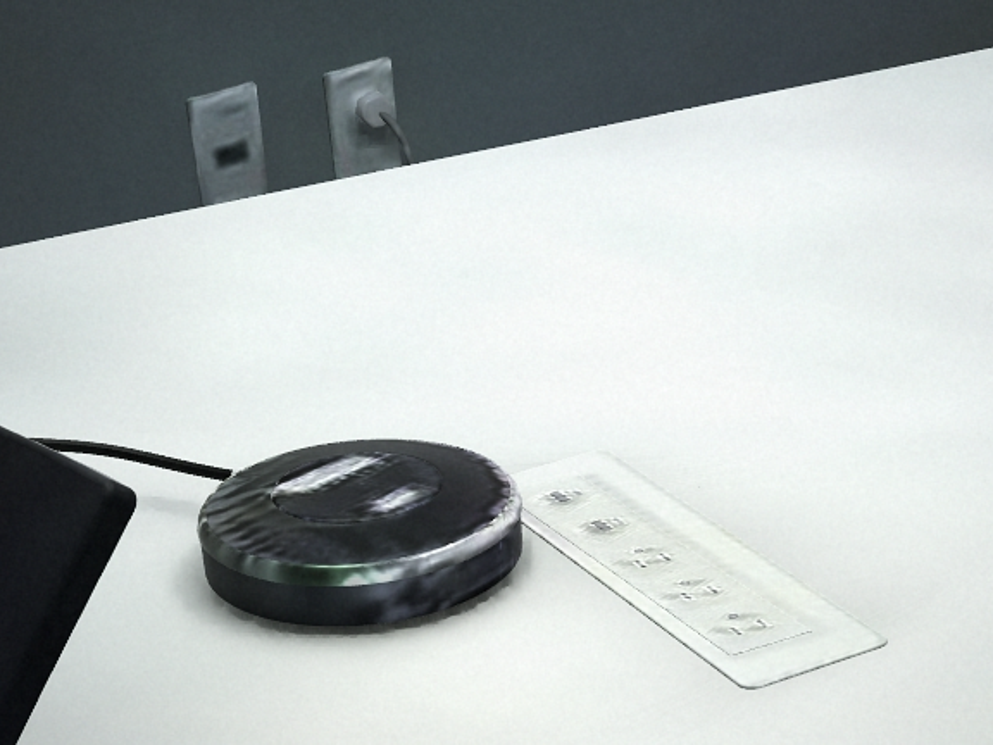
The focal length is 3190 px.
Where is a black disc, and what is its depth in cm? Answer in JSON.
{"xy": [402, 528], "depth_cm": 130.5}
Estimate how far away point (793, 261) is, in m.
1.676
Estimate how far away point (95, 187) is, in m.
2.859
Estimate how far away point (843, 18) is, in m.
3.186
